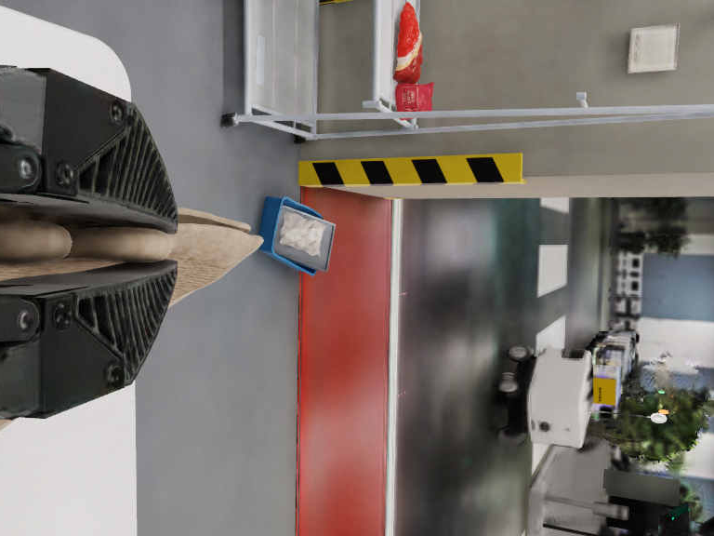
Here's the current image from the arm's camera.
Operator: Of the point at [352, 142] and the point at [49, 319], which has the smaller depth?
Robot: point at [49, 319]
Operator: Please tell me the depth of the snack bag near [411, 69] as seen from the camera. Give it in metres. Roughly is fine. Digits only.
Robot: 1.8
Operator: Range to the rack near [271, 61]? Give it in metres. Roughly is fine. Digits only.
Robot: 1.9
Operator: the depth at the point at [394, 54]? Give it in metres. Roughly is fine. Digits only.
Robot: 1.8
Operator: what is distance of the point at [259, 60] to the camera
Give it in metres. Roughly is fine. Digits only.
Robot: 1.9
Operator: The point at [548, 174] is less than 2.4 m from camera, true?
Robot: Yes.
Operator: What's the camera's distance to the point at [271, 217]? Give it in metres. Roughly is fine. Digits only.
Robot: 2.0
